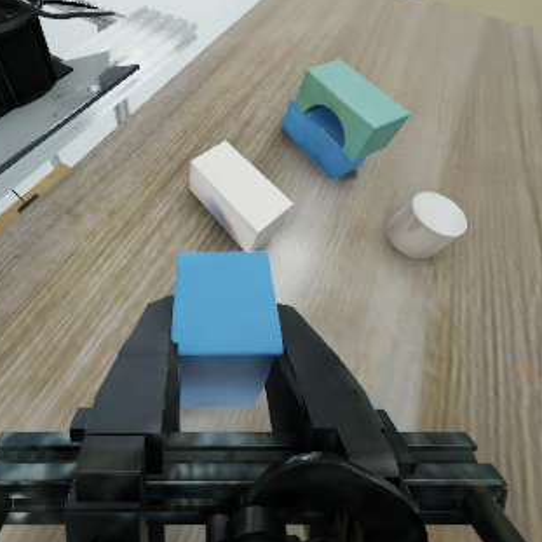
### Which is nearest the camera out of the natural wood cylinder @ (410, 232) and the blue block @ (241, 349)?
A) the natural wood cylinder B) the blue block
B)

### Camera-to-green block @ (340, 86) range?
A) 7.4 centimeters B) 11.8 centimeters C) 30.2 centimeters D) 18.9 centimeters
D)

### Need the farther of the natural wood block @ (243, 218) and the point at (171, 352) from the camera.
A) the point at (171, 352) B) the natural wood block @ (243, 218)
B)

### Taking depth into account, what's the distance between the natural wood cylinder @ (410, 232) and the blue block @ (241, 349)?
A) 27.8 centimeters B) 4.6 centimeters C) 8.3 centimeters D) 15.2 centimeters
D)

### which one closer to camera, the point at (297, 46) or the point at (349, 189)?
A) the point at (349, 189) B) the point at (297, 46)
A)

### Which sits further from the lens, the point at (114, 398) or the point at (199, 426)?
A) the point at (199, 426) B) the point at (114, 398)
A)

